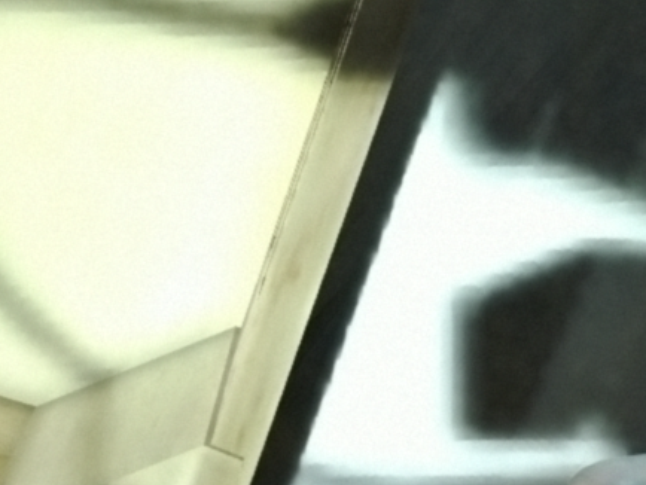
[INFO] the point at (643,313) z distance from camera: 31.3 cm
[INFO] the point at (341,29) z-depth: 29.3 cm
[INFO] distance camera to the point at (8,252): 31.2 cm
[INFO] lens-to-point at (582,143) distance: 30.1 cm
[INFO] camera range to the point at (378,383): 32.1 cm
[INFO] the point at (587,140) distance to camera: 30.1 cm
